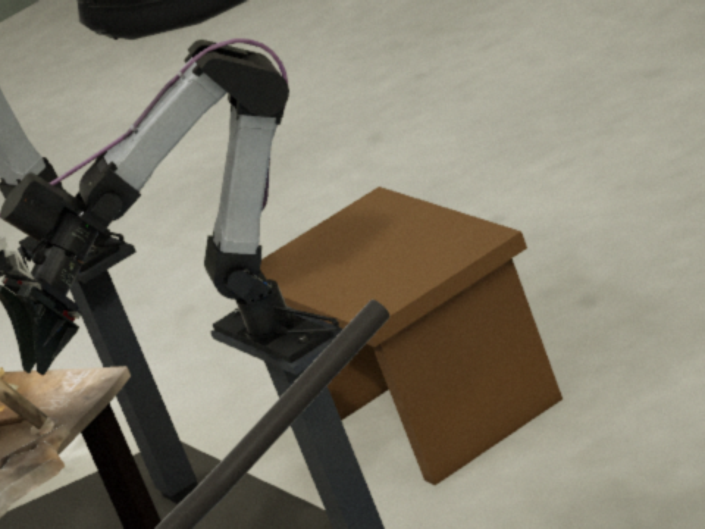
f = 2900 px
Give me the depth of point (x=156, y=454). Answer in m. Roughly 4.62 m.
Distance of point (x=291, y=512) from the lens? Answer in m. Roughly 4.51 m.
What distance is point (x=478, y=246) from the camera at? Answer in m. Roughly 4.41 m.
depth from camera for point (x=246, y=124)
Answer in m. Roughly 3.83 m.
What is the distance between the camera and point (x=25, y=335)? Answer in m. Roughly 3.85 m.
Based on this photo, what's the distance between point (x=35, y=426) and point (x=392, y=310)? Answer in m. Roughly 0.61 m.
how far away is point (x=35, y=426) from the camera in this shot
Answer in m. Roughly 4.00 m.
